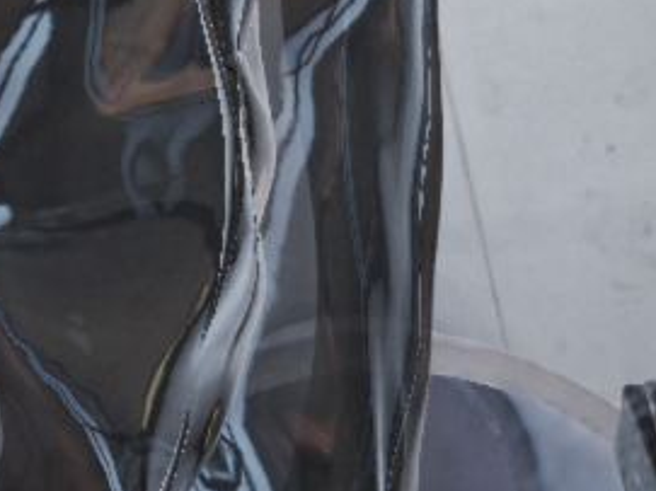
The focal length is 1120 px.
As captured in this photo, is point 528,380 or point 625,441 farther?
point 528,380

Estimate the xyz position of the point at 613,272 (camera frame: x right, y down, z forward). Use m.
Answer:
(0.140, 0.013, 0.553)

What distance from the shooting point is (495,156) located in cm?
54.9

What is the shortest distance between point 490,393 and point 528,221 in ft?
0.283

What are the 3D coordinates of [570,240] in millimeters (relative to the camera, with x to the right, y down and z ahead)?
(119, -2, 552)

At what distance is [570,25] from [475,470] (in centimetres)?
22.2

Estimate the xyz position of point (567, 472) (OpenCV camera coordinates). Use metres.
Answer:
(0.103, 0.098, 0.486)

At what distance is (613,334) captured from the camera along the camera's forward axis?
55.4cm

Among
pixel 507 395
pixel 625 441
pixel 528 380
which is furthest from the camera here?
pixel 507 395

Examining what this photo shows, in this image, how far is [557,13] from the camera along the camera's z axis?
546mm

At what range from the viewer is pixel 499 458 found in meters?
0.550

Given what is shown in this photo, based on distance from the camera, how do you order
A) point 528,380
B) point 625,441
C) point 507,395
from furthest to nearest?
point 507,395 > point 528,380 > point 625,441

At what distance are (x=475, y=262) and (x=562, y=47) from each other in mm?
113

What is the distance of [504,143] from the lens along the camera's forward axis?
0.549 metres

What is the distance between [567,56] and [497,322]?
13.5cm

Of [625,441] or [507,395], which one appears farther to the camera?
[507,395]

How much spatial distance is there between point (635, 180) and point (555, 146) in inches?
1.67

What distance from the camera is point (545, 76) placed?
547 mm

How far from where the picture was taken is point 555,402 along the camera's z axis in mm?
314

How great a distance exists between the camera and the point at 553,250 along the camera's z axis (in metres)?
0.552

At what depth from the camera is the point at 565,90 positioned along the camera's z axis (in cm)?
54.8

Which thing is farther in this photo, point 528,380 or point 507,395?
point 507,395

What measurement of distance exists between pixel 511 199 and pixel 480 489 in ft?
0.468
